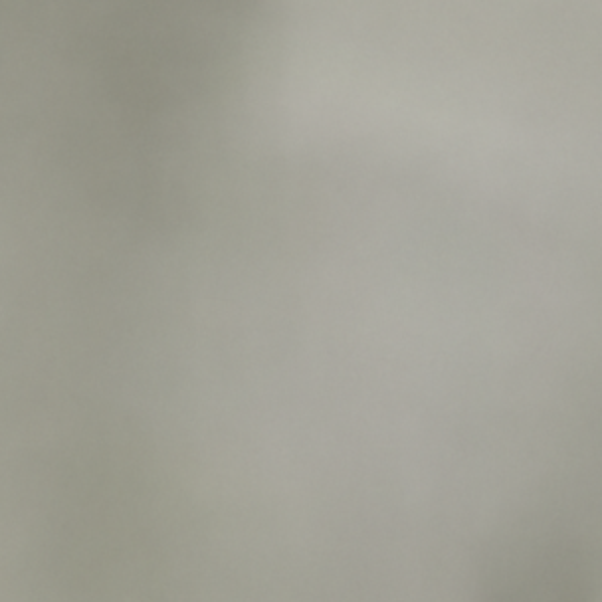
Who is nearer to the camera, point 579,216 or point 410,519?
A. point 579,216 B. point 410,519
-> B.
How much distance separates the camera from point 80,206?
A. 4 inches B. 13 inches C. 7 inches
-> B.
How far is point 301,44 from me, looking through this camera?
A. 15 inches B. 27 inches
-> A.
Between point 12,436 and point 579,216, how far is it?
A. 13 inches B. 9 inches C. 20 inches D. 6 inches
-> D.
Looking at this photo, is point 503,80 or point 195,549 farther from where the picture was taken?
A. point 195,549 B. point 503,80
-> B.
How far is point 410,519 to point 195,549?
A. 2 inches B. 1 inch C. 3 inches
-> A.
